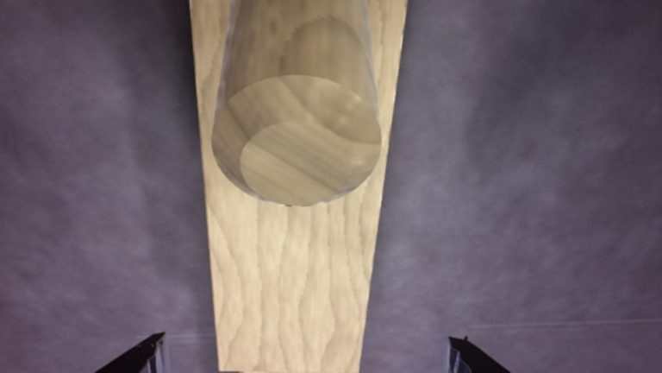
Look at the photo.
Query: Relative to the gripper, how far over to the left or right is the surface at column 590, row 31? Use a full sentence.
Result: The sideways correction needed to align the end effector with the surface at column 590, row 31 is 49 millimetres to the right.
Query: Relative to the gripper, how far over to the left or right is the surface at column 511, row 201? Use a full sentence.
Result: The sideways correction needed to align the end effector with the surface at column 511, row 201 is 42 millimetres to the right.
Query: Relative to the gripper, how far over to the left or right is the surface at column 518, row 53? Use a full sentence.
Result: The sideways correction needed to align the end effector with the surface at column 518, row 53 is 37 millimetres to the right.
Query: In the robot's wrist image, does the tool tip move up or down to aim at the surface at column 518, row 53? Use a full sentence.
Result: In my own camera frame, to point at the surface at column 518, row 53 I have to go up.
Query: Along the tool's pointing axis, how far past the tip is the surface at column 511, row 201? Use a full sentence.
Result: The axial distance from the jaws to the surface at column 511, row 201 is 30 millimetres.
